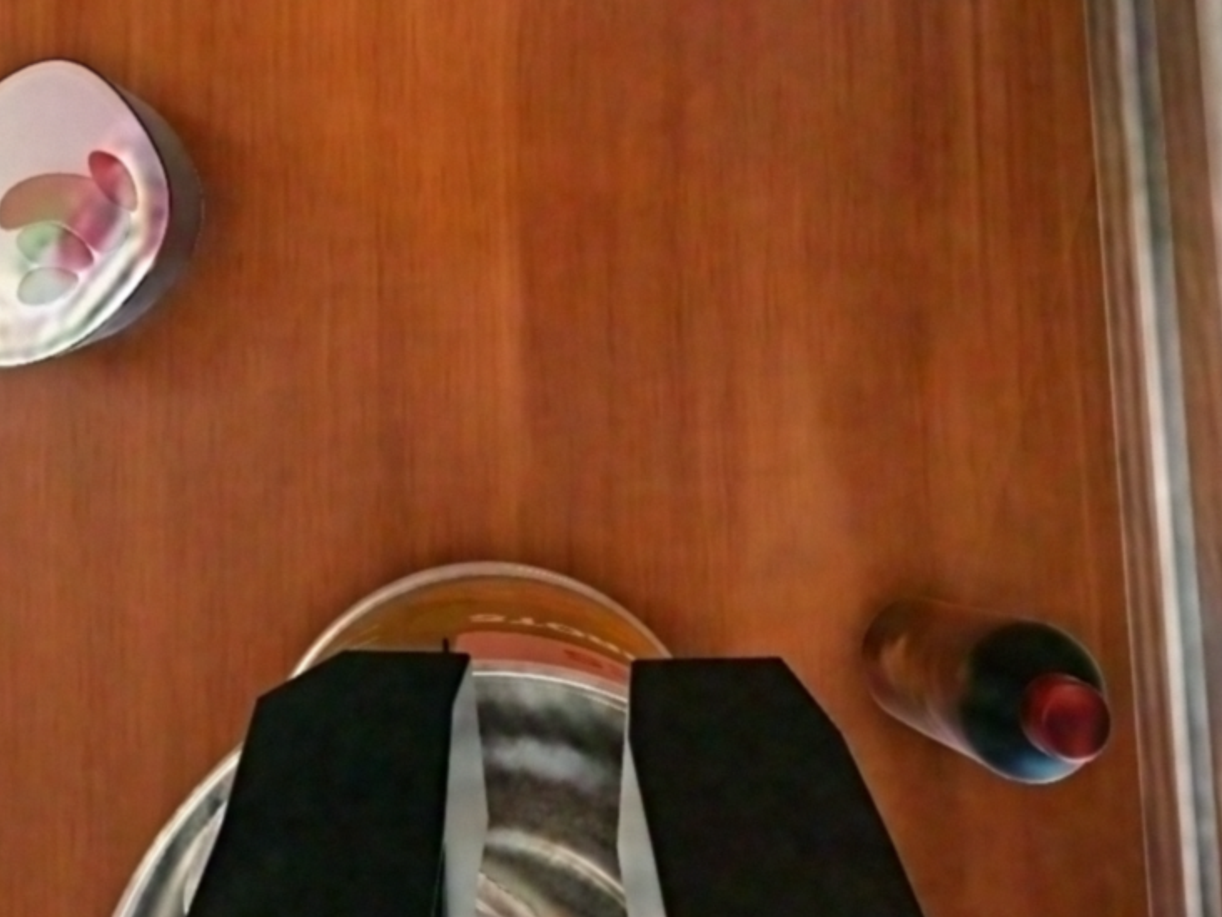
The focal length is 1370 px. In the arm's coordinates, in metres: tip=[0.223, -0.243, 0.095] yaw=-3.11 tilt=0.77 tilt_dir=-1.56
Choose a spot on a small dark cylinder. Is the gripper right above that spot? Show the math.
Small dark cylinder: at (957, 677)
Where the gripper would land: (543, 678)
Gap right in the picture ≈ 0.048 m
Gap up in the picture ≈ -0.007 m
Picture right, in the arm's axes = (cos(yaw), sin(yaw)) = (cos(-3.11), sin(-3.11)) = (-1.000, -0.032)
Picture up, in the arm's axes = (-sin(yaw), cos(yaw)) = (0.032, -1.000)
Move = gap right × picture right + gap up × picture up = 0.048 × (-1.000, -0.032) + (-0.007) × (0.032, -1.000) = (-0.048, 0.005) m
Goal = tip + move = (0.223, -0.243) + (-0.048, 0.005) = (0.175, -0.238) m
Length of the move = √((-0.048)² + 0.005²) = 0.048 m
Lined up (within 0.02 m)? 0.048 ≥ 0.02, so no
